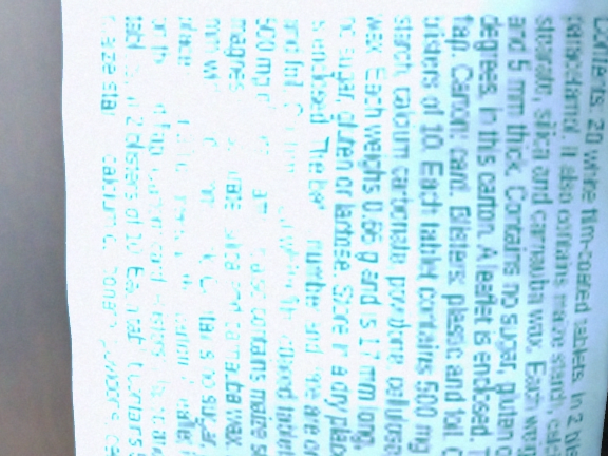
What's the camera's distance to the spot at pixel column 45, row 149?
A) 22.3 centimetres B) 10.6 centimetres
B
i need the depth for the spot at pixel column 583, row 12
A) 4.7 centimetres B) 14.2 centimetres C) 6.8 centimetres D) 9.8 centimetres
C
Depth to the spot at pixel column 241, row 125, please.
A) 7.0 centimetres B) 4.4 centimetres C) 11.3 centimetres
A
